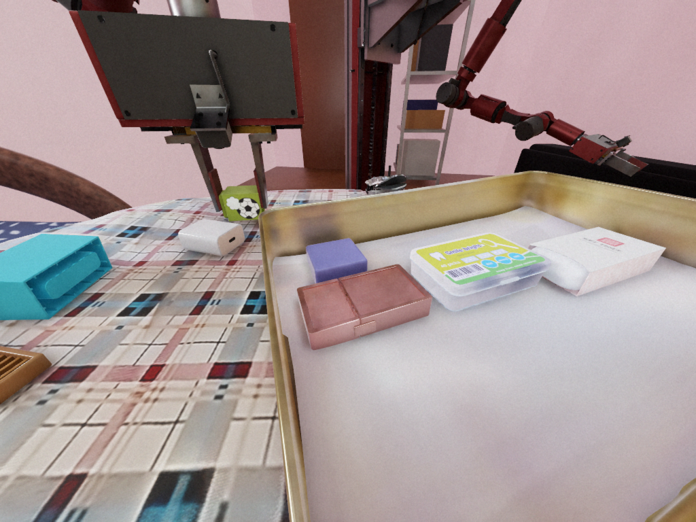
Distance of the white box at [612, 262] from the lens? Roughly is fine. 16 centimetres, roughly.
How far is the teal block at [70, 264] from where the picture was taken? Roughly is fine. Depth: 18 centimetres.
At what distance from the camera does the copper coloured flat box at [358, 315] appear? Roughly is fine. Roughly 13 centimetres.
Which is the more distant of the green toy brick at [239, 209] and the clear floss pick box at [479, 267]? The more distant is the green toy brick.
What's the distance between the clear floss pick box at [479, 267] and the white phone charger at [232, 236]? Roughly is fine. I'd say 22 centimetres.
